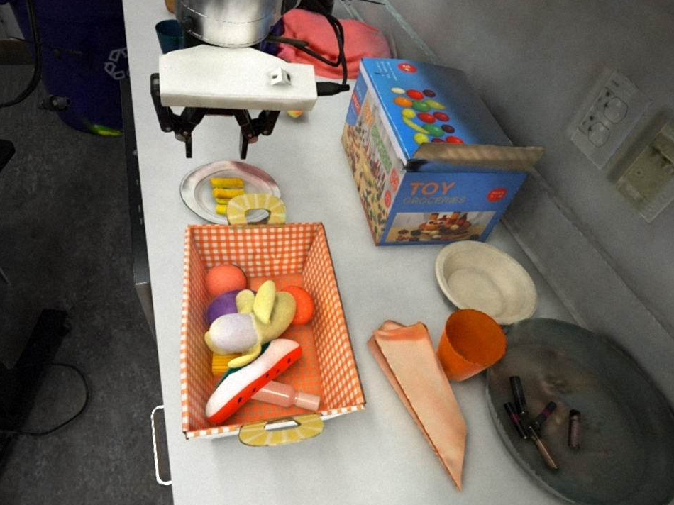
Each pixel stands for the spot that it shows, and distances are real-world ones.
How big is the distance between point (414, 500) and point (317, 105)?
2.531 feet

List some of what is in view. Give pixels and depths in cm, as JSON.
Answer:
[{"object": "peach-orange wedge", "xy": [435, 399], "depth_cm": 55.8}, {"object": "orange cup", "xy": [462, 359], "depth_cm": 54.7}, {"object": "beige bowl", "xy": [473, 274], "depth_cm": 74.1}, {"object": "blue play food box", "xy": [452, 159], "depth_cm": 62.3}, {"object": "toy watermelon slice", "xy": [241, 379], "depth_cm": 48.9}]

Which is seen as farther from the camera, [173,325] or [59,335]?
[59,335]

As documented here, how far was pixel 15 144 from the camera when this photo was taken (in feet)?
6.469

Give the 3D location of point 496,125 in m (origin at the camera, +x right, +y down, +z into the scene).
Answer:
(0.255, -0.202, 0.733)

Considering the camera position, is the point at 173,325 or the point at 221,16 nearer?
the point at 221,16

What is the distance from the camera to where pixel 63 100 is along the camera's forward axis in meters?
0.514

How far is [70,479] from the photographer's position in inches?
47.44

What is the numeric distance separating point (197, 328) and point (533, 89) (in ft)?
2.131

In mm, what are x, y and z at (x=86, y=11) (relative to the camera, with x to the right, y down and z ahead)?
(-929, -894, 1670)

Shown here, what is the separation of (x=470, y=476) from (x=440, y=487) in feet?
0.136

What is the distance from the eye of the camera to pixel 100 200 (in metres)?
1.849

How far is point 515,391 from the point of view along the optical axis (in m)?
0.602

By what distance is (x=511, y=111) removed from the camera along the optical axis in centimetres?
81.5

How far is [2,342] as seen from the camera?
4.616 feet

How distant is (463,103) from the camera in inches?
29.53

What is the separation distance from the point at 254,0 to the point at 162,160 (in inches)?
18.81

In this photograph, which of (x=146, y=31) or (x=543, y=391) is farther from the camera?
(x=146, y=31)
